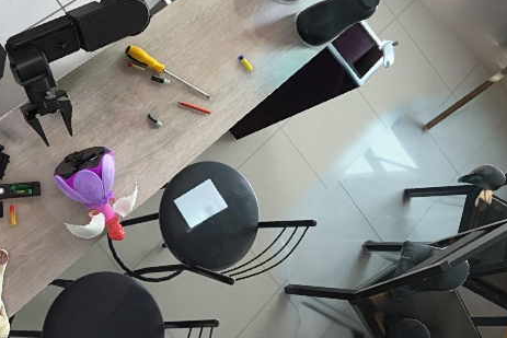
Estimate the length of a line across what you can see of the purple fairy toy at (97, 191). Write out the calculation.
Real size: about 18.3 cm
Edge pixels: (87, 147), (105, 225)
Apparent size = sqrt((105 - 87)^2 + (225 - 147)^2) = 80 px
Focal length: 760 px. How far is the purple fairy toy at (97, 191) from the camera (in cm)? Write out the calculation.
Distance from the camera = focal length * real size / apparent size = 760 * 18.3 / 80 = 173.8 cm
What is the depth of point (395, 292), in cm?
274.0
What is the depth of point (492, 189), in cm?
294.2
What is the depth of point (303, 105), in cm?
275.8
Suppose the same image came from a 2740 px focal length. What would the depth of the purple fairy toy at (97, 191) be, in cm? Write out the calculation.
Distance from the camera = focal length * real size / apparent size = 2740 * 18.3 / 80 = 626.8 cm
